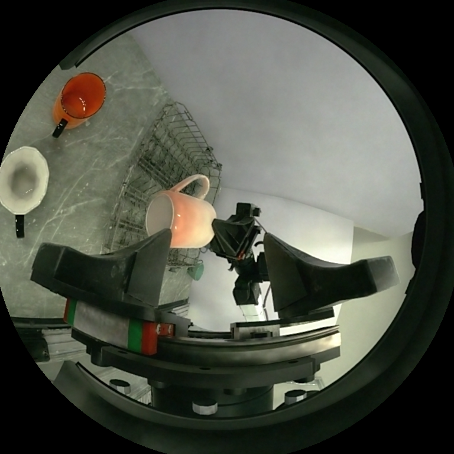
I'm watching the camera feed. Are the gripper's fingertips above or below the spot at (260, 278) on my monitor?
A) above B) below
A) above
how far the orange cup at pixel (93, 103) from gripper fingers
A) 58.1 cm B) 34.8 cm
B) 34.8 cm
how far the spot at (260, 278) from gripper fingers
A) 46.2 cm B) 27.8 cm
B) 27.8 cm
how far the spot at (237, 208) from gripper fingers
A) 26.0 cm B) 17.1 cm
A) 26.0 cm
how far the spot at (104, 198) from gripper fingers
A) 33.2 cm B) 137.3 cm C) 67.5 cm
A) 33.2 cm
